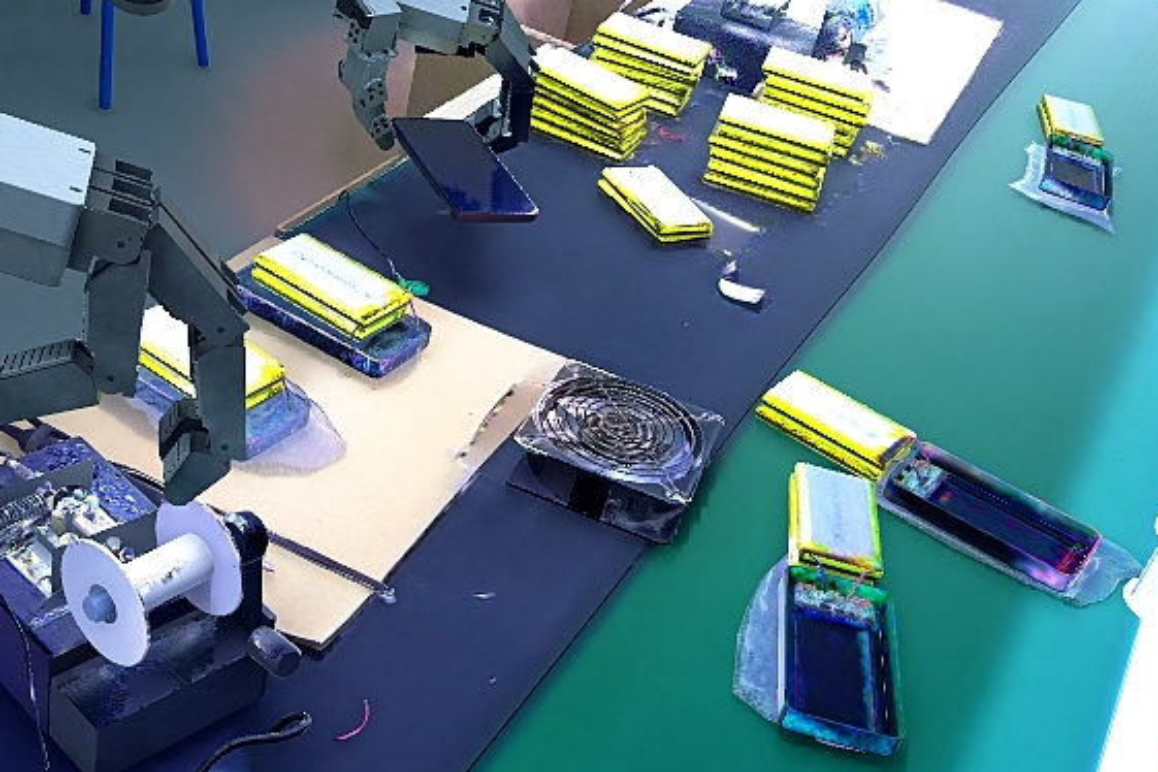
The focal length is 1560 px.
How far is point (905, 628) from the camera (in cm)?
107.1
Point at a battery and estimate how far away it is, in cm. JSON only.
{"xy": [298, 277], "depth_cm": 117.5}
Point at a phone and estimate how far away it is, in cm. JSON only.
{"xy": [461, 153], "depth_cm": 129.4}
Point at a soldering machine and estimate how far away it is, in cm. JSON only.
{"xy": [67, 618], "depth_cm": 82.9}
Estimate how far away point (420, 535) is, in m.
1.04
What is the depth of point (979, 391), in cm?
134.3
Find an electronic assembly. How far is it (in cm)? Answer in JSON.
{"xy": [1080, 149], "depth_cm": 179.0}
